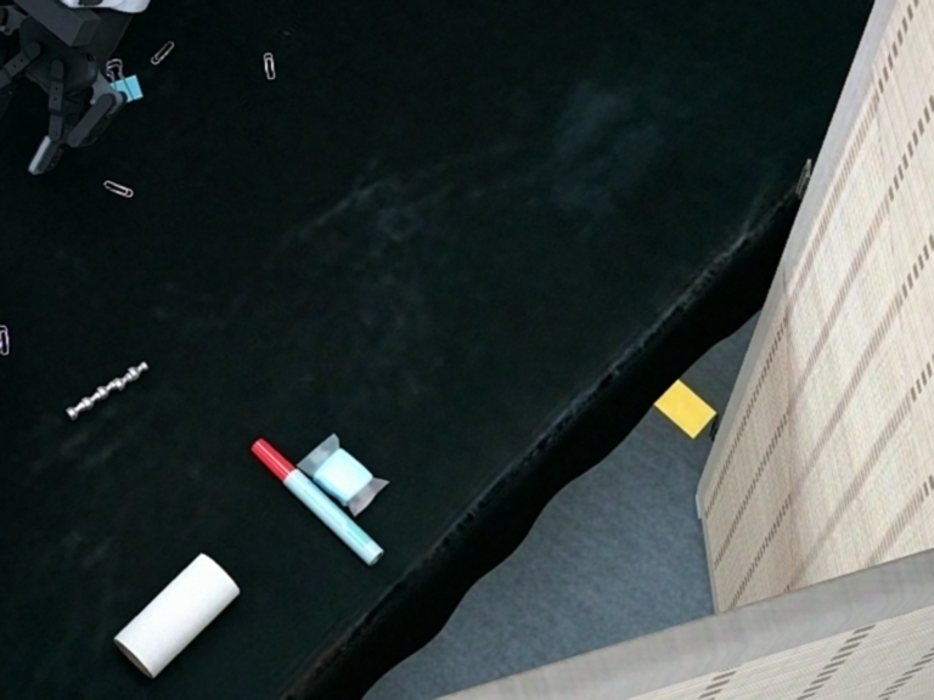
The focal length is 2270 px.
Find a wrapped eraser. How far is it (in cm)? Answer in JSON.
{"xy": [354, 494], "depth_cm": 192.3}
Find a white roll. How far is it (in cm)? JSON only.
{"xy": [145, 633], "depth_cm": 183.5}
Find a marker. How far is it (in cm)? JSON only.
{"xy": [321, 502], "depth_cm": 191.3}
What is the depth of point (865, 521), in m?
1.897
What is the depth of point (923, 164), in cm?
160.9
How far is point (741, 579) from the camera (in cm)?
245.4
